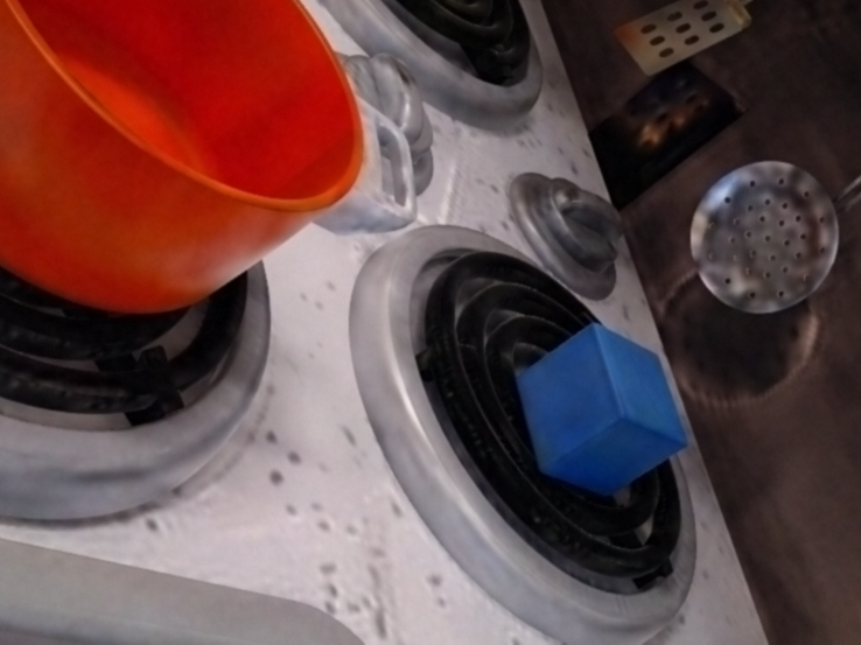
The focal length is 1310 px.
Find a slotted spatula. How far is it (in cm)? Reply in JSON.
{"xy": [732, 15], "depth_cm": 45.3}
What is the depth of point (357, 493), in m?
0.308
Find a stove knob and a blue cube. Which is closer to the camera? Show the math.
Stove knob: pixel (566, 203), depth ≈ 45.9 cm
Blue cube: pixel (624, 401), depth ≈ 32.9 cm
Comparison: 32.9 < 45.9
Closer to the camera: blue cube
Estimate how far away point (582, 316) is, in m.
0.411
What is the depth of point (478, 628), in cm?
31.5
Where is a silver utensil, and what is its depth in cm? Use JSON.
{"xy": [739, 288], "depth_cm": 40.8}
